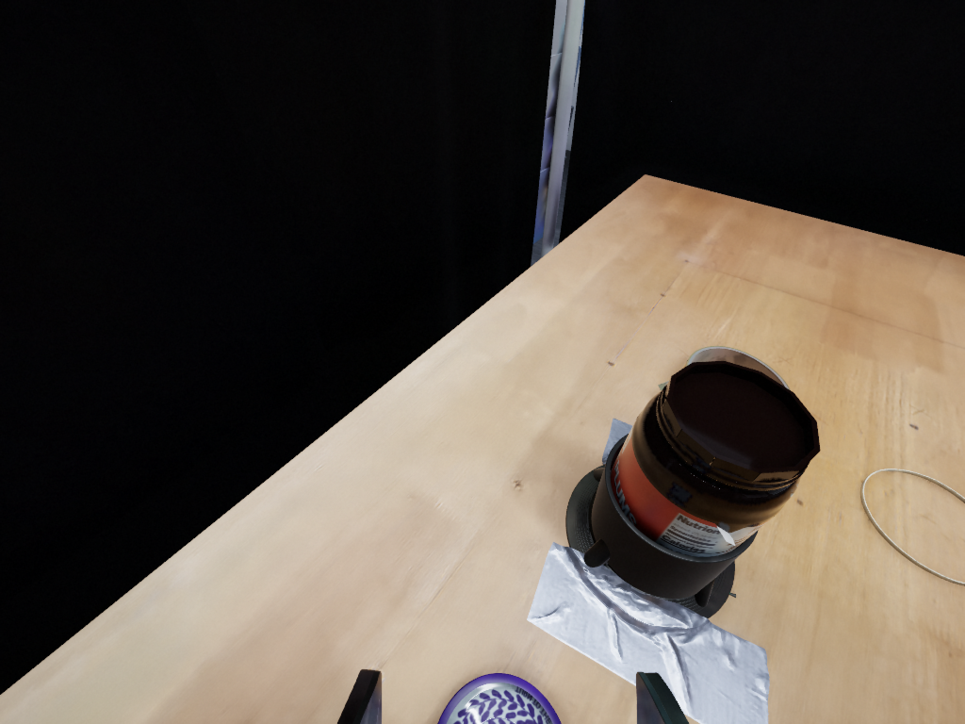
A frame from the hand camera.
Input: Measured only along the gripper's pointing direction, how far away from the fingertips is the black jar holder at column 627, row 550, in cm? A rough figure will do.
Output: 7 cm from the fingertips.
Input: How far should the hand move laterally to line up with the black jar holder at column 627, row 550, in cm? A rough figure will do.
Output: About 7 cm right, I think.
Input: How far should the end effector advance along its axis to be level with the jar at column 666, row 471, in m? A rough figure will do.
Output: Roughly 0.02 m.
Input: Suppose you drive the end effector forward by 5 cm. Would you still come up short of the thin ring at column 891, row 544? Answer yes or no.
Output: Yes.
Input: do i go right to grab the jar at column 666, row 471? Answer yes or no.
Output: Yes.
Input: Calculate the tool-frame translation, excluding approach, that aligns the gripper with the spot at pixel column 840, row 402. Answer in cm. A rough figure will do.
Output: It's 30 cm right and 9 cm up.
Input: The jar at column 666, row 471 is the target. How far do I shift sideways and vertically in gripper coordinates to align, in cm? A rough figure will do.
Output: Go 7 cm right and 7 cm up.
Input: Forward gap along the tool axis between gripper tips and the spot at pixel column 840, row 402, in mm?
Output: Looks like 191 mm.
